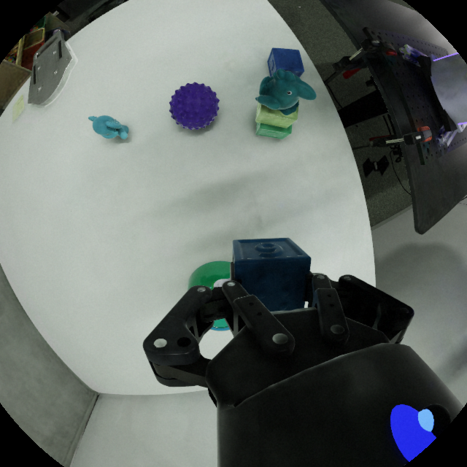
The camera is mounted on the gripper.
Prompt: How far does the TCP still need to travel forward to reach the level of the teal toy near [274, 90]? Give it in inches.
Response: Still 2.8 inches.

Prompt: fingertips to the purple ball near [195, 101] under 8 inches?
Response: no

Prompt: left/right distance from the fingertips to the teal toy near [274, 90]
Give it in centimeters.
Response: It comes to 2.5 centimeters to the right.

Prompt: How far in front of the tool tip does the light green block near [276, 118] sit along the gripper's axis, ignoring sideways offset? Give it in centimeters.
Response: 13.0 centimeters from the fingertips.

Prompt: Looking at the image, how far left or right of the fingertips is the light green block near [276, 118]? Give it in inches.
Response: My estimate is 1.6 inches to the right.

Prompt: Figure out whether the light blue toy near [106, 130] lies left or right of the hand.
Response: Pretty sure it's left.

